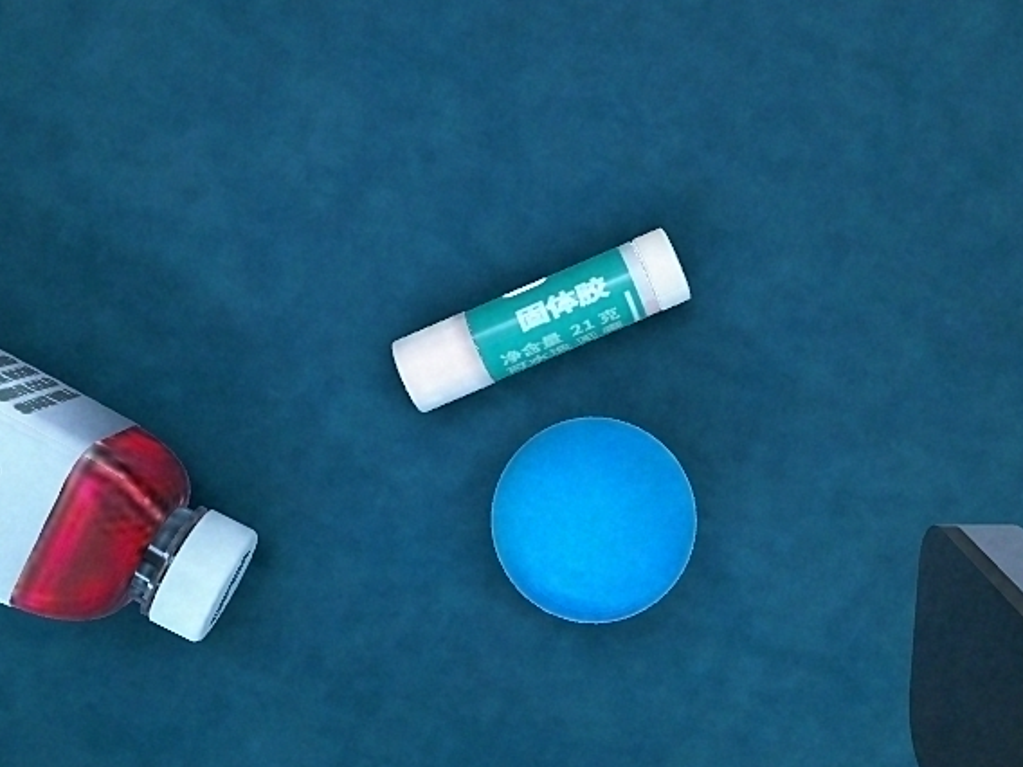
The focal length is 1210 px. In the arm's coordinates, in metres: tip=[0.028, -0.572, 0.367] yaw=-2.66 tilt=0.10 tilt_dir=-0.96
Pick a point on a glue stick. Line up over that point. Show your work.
Glue stick: pixel (526, 326)
Going straight down, the gripper lands at: (526, 339)
Error right in the image ≈ 0.000 m
Error up in the image ≈ 0.004 m
Image right, in the arm's axes = (cos(yaw), sin(yaw)) = (cos(-2.66), sin(-2.66)) = (-0.886, -0.463)
Image up, in the arm's axes = (-sin(yaw), cos(yaw)) = (0.463, -0.886)
Move = error right × image right + error up × image up = 0.000 × (-0.886, -0.463) + 0.004 × (0.463, -0.886) = (0.002, -0.004) m
Target = tip + move = (0.028, -0.572) + (0.002, -0.004) = (0.030, -0.576) m
Length of the move = √(0.002² + (-0.004)²) = 0.004 m
Lined up already (within 0.02 m)? 0.004 < 0.02, so yes
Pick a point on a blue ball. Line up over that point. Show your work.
Blue ball: pixel (602, 548)
Going straight down, the gripper lands at: (526, 339)
Error right in the image ≈ 0.024 m
Error up in the image ≈ -0.056 m
Image right, in the arm's axes = (cos(yaw), sin(yaw)) = (cos(-2.66), sin(-2.66)) = (-0.886, -0.463)
Image up, in the arm's axes = (-sin(yaw), cos(yaw)) = (0.463, -0.886)
Move = error right × image right + error up × image up = 0.024 × (-0.886, -0.463) + (-0.056) × (0.463, -0.886) = (-0.047, 0.039) m
Target = tip + move = (0.028, -0.572) + (-0.047, 0.039) = (-0.019, -0.533) m
Length of the move = √((-0.047)² + 0.039²) = 0.061 m
Lined up already (within 0.02 m)? 0.061 ≥ 0.02, so no
